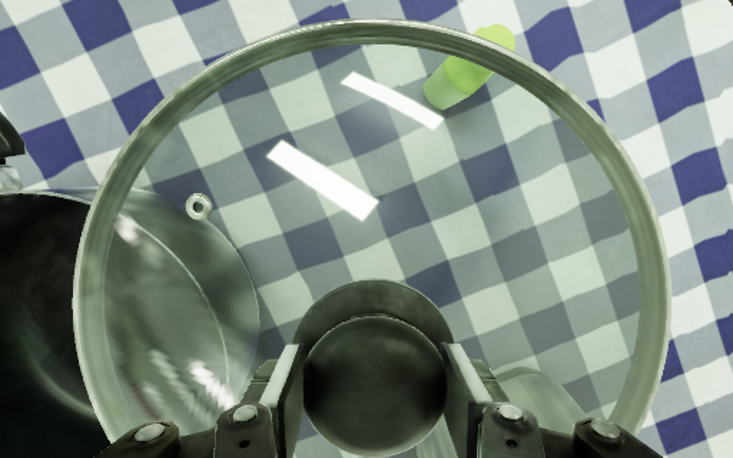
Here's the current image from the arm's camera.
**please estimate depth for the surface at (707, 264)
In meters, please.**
approx. 0.362 m

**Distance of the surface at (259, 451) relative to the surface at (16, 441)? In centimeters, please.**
approx. 38.6 cm

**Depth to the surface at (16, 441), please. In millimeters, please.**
approx. 320 mm

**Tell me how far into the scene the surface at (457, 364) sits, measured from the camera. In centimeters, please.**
approx. 11.4 cm

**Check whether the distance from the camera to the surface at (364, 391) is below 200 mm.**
yes

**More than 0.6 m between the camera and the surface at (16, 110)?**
no

